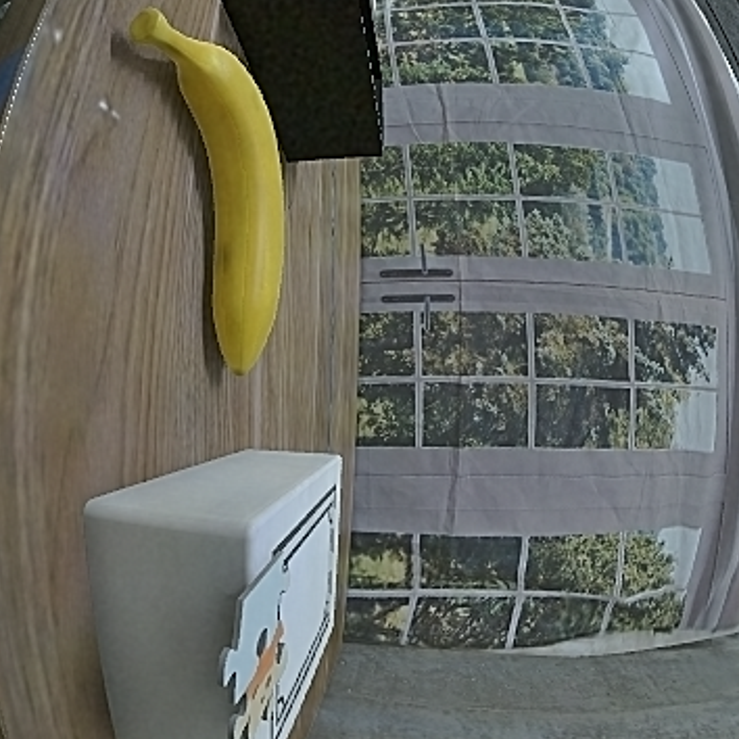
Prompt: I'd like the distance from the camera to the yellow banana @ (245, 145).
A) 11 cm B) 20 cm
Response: B

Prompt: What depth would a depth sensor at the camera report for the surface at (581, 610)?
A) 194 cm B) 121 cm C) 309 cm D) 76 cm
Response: D

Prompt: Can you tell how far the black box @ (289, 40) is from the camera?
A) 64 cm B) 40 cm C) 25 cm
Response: C

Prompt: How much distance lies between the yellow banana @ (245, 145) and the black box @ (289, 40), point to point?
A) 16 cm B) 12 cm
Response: B

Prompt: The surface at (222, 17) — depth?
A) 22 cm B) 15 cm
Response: A

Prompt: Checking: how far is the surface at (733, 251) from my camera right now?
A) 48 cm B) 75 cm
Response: B

